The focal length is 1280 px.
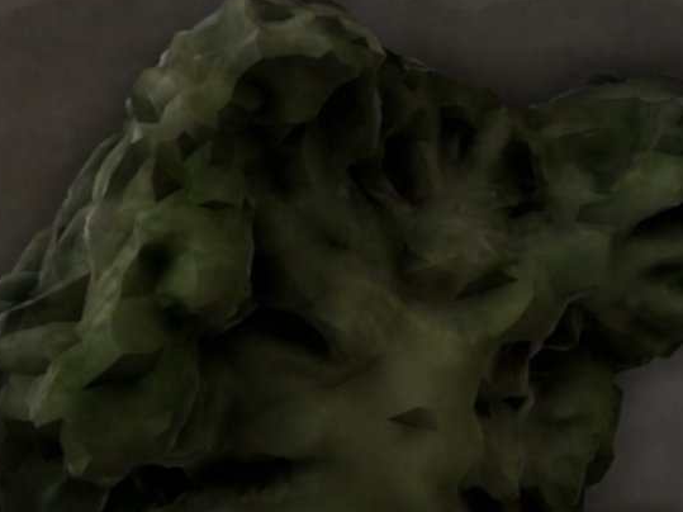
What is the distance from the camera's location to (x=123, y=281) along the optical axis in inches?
3.20

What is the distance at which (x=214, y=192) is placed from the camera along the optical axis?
0.267 feet

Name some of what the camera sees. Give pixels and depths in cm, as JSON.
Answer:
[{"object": "broccoli floret", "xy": [243, 385], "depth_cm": 8.9}]

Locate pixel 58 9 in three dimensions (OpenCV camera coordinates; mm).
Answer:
(-25, -21, 111)

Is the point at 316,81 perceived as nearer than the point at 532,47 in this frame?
Yes

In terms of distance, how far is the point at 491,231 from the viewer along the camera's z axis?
9.4 centimetres

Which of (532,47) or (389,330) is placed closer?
(389,330)

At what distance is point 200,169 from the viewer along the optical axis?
82 mm

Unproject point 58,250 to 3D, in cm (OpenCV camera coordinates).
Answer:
(-2.0, 0.0, 9.0)

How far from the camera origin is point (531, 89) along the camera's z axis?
0.12 m

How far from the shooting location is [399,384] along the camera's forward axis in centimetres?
8.9

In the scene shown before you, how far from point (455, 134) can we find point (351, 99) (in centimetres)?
1.6

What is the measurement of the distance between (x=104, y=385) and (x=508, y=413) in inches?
1.31

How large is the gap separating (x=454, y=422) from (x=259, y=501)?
0.048ft

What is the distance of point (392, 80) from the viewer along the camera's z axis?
9.3 centimetres

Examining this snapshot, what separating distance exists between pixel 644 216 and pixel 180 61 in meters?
0.04

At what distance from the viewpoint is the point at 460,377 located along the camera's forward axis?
9.0cm
